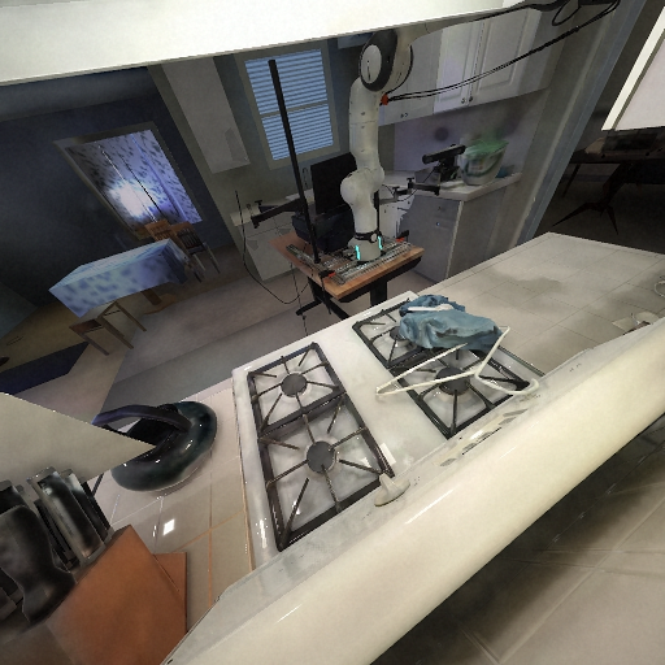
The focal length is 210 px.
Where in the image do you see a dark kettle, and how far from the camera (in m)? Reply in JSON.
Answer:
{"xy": [196, 414], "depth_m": 0.543}

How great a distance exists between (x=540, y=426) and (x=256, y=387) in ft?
2.11

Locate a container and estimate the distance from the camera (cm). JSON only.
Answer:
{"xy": [476, 168], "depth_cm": 159.1}

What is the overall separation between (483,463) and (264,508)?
1.452 ft

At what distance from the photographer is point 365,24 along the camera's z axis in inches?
9.97

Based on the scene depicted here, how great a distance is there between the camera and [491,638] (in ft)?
0.58

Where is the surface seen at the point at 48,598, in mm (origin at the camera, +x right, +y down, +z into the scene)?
(-304, 285, 220)

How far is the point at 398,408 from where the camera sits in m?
0.53

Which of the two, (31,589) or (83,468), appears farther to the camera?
(83,468)

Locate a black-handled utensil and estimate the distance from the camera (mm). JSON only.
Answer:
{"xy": [35, 573], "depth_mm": 221}

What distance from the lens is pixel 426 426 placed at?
1.612 feet

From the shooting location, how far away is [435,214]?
75.30 inches

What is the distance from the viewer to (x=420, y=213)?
2069mm

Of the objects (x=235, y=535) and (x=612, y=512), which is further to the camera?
(x=235, y=535)

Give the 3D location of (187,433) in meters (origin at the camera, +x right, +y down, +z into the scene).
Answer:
(-0.341, 0.237, 0.484)

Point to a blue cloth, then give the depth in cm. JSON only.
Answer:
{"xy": [425, 334], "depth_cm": 58.5}

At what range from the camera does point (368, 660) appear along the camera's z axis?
0.483 ft

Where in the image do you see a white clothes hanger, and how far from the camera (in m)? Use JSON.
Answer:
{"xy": [470, 372], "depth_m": 0.447}

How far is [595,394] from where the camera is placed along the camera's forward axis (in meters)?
0.24

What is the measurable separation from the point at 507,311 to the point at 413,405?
47.7 cm

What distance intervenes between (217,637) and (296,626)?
0.07 m

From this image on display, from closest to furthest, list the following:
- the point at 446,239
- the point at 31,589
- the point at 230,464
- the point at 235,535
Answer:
the point at 31,589
the point at 235,535
the point at 230,464
the point at 446,239

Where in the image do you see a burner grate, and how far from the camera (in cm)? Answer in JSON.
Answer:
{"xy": [337, 390], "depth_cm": 58.4}
